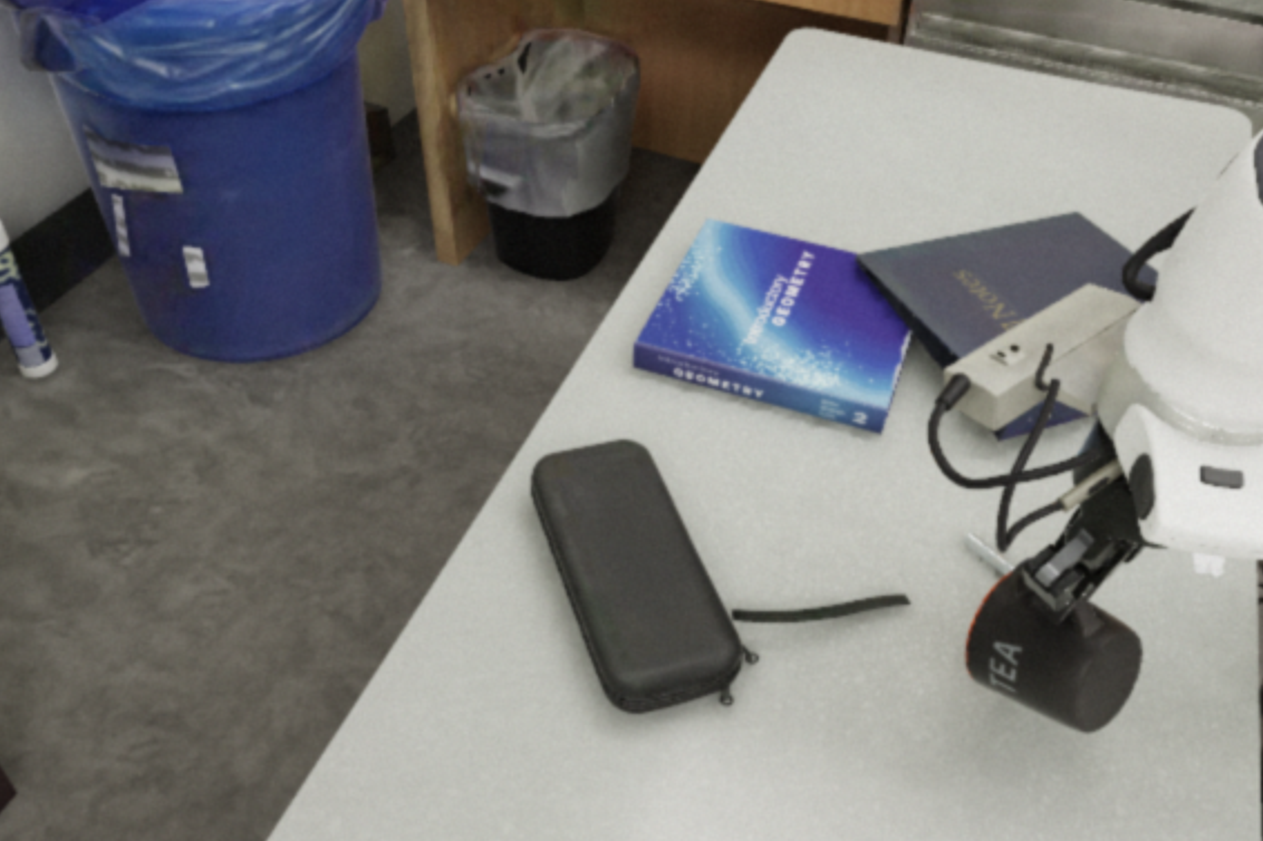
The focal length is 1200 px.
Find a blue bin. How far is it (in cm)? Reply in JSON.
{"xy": [139, 63], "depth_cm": 173.0}
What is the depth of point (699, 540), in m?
0.959
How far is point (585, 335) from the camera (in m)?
2.270
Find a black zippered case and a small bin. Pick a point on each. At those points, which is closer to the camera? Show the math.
Black zippered case: pixel (634, 547), depth ≈ 89.4 cm
Small bin: pixel (523, 101), depth ≈ 235.1 cm
Depths: 89.4 < 235.1
Closer: black zippered case
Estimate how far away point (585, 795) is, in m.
0.796
